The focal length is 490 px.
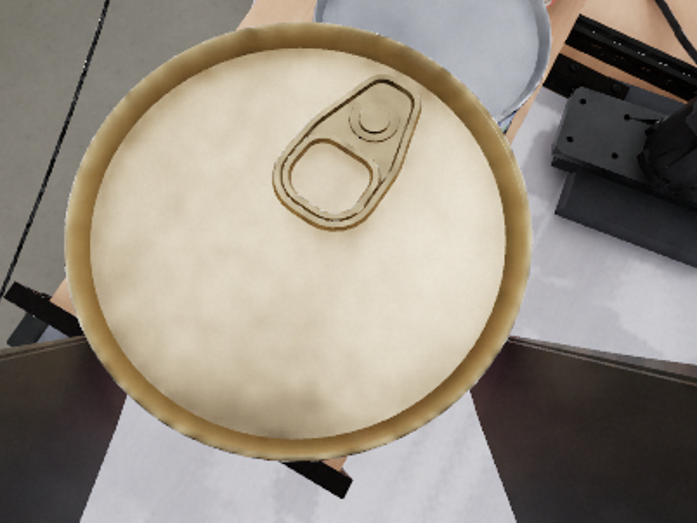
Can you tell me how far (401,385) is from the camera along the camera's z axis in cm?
8.5

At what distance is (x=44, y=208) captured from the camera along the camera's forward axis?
127.9cm

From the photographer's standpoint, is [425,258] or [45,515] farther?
[425,258]

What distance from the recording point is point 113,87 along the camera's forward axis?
140.3 centimetres

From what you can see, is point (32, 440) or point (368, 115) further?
point (368, 115)

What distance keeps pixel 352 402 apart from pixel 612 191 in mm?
454

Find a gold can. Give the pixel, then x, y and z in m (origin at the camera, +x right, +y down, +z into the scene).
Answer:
[475,118], at (0.024, -0.027, 0.100)

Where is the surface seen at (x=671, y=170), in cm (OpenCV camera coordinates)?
(26.0, -7.2, 43.3)

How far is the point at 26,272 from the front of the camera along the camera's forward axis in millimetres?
1225

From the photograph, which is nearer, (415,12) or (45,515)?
(45,515)

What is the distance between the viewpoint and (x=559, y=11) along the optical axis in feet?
1.162

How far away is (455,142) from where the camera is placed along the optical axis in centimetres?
10.0

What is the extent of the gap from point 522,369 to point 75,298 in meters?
0.077

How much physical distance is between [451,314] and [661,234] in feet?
1.464

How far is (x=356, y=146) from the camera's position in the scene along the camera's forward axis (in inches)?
3.83

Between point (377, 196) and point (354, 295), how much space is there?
0.019 m

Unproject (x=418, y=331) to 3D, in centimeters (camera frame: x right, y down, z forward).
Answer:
(1.2, 1.3, 8.8)

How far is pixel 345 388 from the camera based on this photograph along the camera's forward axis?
8.4 centimetres
